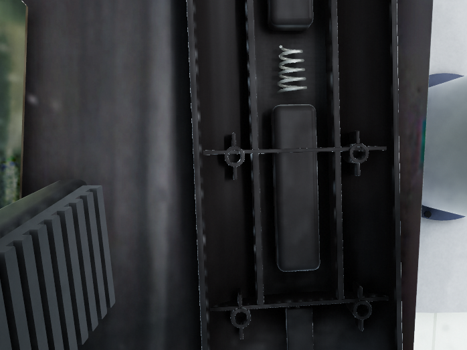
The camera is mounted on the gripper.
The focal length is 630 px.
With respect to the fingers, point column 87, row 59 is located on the left.
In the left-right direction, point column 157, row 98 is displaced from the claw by 0.036 m left.
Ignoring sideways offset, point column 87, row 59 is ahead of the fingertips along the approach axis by 0.037 m.
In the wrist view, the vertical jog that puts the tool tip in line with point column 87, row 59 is 0.027 m up.
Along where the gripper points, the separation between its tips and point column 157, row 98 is 0.038 m.
